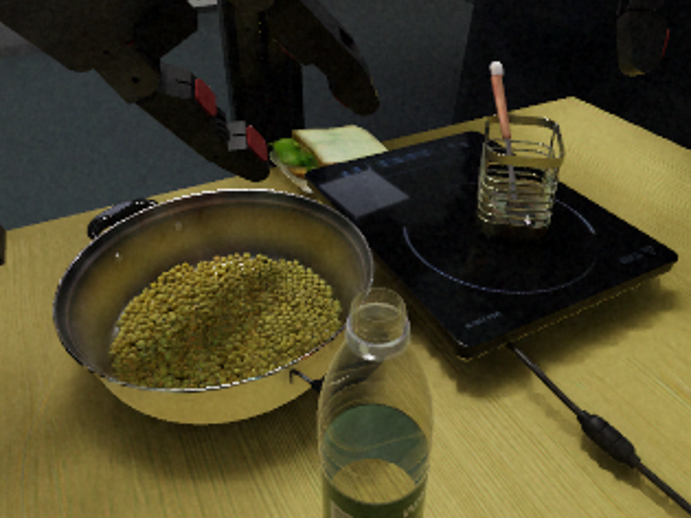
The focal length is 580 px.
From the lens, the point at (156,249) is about 62 centimetres away.
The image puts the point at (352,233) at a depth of 58 centimetres.
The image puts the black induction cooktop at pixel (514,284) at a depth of 55 centimetres.
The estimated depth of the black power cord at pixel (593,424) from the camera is 46 centimetres.
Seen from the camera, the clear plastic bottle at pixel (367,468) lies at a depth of 30 centimetres.
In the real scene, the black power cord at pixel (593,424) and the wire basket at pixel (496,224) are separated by 22 centimetres, point to point.
